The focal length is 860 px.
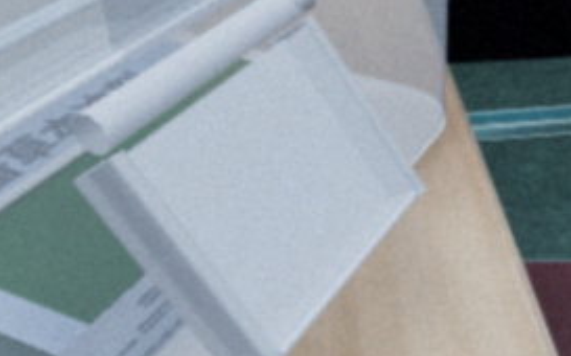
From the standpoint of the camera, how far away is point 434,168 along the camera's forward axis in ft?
0.992

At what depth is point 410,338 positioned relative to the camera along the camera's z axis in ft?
0.772

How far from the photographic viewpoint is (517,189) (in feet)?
4.300

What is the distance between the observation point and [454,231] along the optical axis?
0.893 feet

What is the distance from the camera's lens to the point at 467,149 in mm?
311

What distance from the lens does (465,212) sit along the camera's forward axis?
0.280 metres
